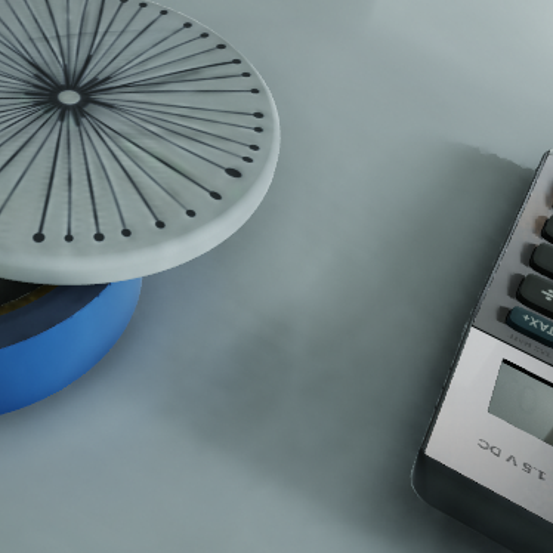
Q1. Please compute the straight-line distance between the surface at x=266, y=37 and the surface at x=323, y=212. Use cm. Tell me briefly.
A1. Roughly 8.9 cm in a straight line.

Q2. From the surface at x=99, y=379, how far is the surface at x=61, y=123 (cm)? Tell me briefly.
A2. About 6.1 cm.

Q3. Judging from the image, how far is the surface at x=352, y=377 from the surface at x=309, y=331 (cm)? Answer in a sentence.
A3. The distance is about 1.7 cm.

Q4. How far away does the surface at x=309, y=331 sit from the point where this was shot (cm)? Tell me briefly.
A4. Depth: 18.1 cm.

Q5. The surface at x=352, y=377 — depth (cm)? Answer in a sentence.
A5. That's 17.5 cm.

Q6. Estimate the distance between the camera and the surface at x=389, y=184. Use cm. Tell me briefly.
A6. Maybe 22.7 cm.

Q7. From where this photo was taken, how far away is the surface at x=61, y=123 (cm)? Answer in a sentence.
A7. Its depth is about 16.4 cm.

Q8. So how far away from us is the surface at x=266, y=37 in this picture (cm)? Tell me briefly.
A8. 26.8 cm.

